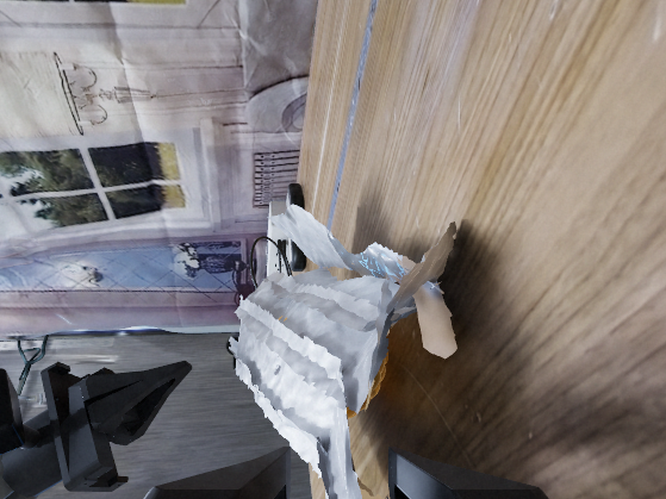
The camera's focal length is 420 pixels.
greater camera distance (the spot at pixel (248, 446), the crumpled sheet at (296, 351)) ... The spot at pixel (248, 446).
the crumpled sheet at (296, 351) ↔ the spot at pixel (423, 285) distance ... 8.0 cm.
the spot at pixel (282, 278) camera distance ... 34.4 cm.
the spot at pixel (614, 239) / the spot at pixel (354, 189) distance ... 27.7 cm.
distance between the spot at pixel (248, 446) and the spot at pixel (282, 278) ... 165.7 cm.
the spot at pixel (148, 450) vs the spot at pixel (423, 285) depth delta ... 148.1 cm.
